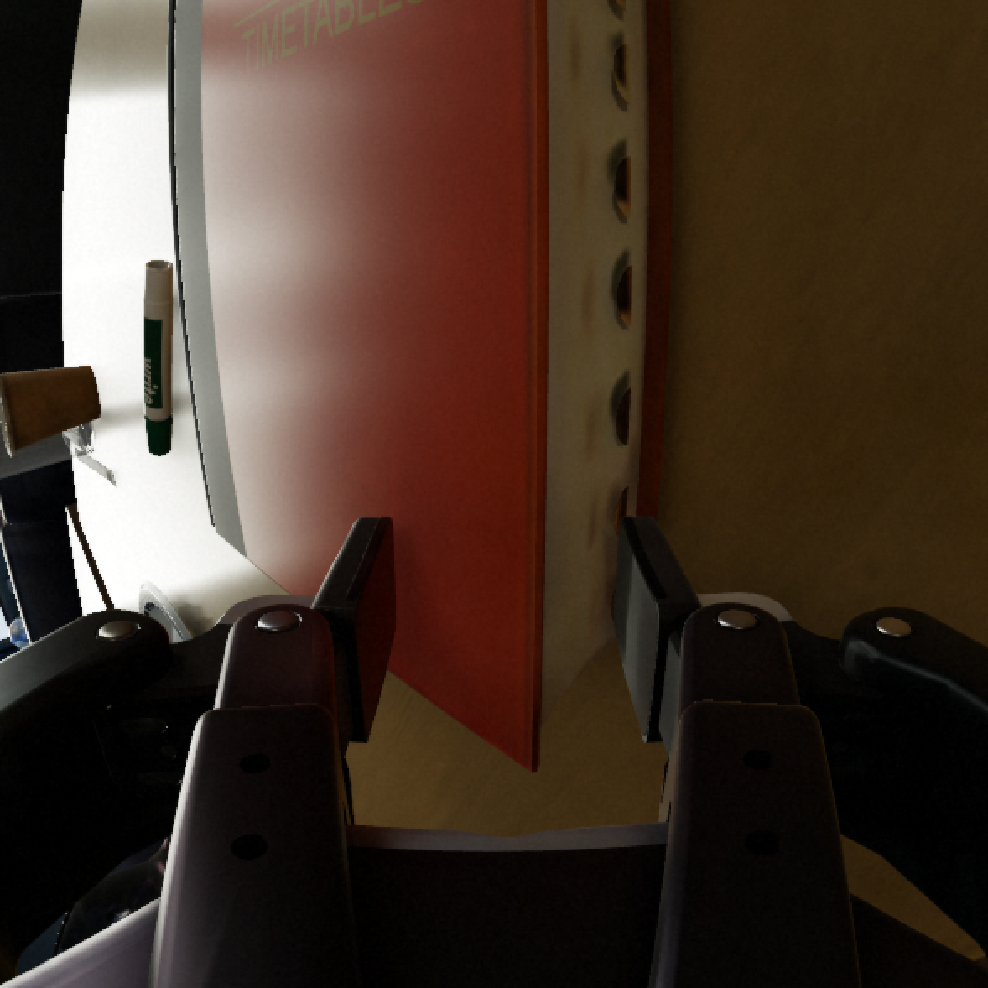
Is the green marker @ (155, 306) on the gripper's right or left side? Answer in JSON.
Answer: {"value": "left"}
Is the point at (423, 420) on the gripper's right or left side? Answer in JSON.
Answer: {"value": "left"}
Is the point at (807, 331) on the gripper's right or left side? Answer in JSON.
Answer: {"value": "right"}
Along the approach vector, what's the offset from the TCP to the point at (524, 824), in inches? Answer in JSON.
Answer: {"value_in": 3}
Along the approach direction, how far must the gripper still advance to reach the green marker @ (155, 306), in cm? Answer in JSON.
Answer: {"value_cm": 23}
